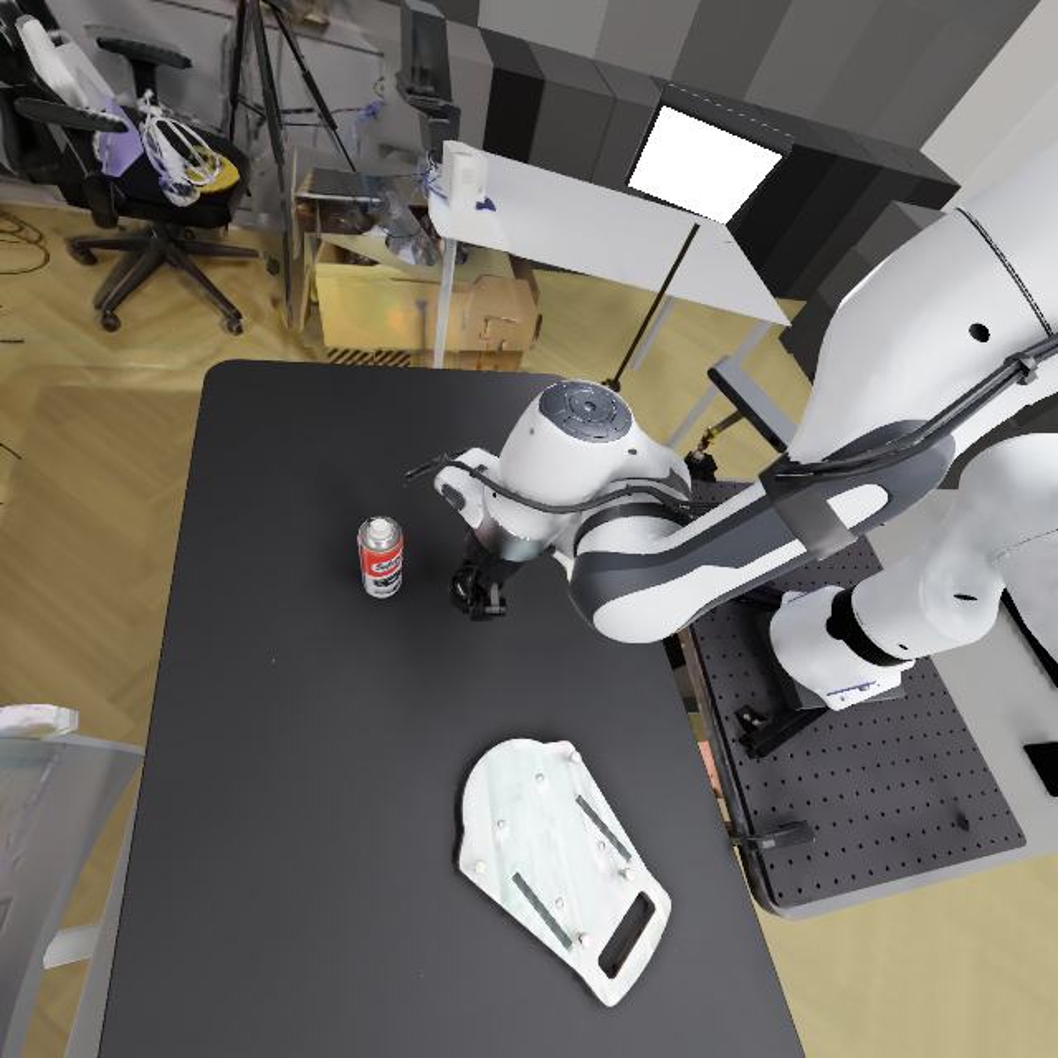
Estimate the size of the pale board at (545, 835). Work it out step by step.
Real size ~ 28.4 cm
Edges: (473, 767), (659, 941)
Size in the image = sqrt((659 - 473)**2 + (941 - 767)**2) = 255 px
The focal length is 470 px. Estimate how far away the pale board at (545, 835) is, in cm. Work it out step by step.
Distance = focal length * real size / size in the image = 470 * 28.4 / 255 = 52.3 cm
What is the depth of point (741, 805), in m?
0.65
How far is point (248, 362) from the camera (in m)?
0.82
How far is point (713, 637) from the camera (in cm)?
75.2
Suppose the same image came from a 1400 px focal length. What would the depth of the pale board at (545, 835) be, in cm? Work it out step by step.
Distance = focal length * real size / size in the image = 1400 * 28.4 / 255 = 155.9 cm
